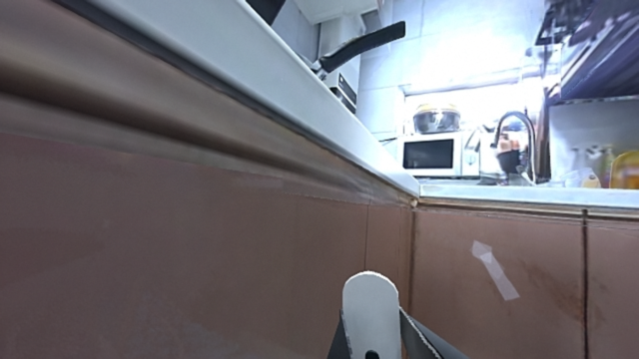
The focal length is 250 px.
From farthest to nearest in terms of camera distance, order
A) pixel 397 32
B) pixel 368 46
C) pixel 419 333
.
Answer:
pixel 368 46 > pixel 397 32 > pixel 419 333

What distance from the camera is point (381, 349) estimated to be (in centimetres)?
6.9

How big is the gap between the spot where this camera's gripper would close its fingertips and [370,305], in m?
0.005

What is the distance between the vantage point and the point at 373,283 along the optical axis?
2.82 inches

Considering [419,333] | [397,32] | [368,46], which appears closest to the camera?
[419,333]

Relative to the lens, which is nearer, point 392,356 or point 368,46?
point 392,356

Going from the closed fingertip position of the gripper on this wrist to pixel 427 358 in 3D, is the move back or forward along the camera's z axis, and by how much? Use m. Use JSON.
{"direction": "back", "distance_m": 0.022}

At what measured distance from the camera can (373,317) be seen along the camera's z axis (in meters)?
0.070

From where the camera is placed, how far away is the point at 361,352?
0.229 ft

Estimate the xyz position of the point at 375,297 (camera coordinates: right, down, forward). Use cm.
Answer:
(1.6, 3.4, 7.1)

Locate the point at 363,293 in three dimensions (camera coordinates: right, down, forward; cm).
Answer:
(1.3, 3.3, 7.2)

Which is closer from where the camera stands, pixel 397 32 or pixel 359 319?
pixel 359 319

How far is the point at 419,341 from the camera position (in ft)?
0.186

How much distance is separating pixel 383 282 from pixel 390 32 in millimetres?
505

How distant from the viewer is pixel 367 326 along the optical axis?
70 millimetres

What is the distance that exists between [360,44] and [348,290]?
1.685ft

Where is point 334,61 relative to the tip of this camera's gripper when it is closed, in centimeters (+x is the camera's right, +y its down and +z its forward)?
(1.7, -28.2, 43.2)

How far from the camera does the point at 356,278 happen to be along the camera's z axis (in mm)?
73

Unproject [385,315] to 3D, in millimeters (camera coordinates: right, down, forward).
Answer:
(19, 38, 70)

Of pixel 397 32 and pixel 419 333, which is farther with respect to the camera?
pixel 397 32

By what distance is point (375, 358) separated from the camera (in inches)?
2.69

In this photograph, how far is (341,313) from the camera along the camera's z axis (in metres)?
0.069
